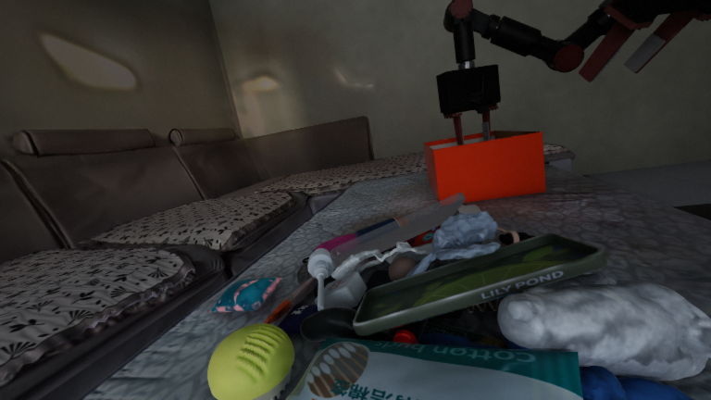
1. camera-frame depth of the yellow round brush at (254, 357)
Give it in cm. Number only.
18.1
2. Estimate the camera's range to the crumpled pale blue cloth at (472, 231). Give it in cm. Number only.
26.6
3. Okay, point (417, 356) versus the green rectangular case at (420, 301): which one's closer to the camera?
point (417, 356)
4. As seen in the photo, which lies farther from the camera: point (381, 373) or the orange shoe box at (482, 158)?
orange shoe box at (482, 158)
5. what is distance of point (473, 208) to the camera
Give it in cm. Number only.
33.2
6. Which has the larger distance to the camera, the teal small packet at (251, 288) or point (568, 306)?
teal small packet at (251, 288)
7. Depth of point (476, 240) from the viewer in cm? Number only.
25.7
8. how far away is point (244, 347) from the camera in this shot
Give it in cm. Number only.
18.6
